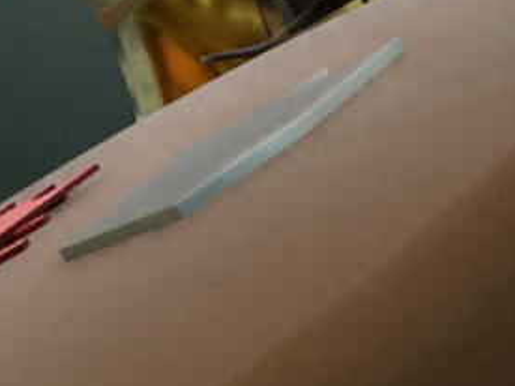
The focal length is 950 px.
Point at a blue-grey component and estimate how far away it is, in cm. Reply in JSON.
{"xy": [257, 143], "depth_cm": 17.5}
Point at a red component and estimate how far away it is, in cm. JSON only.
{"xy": [8, 220], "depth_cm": 26.9}
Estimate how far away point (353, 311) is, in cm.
9.1
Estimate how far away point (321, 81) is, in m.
0.20
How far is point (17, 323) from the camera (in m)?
0.16
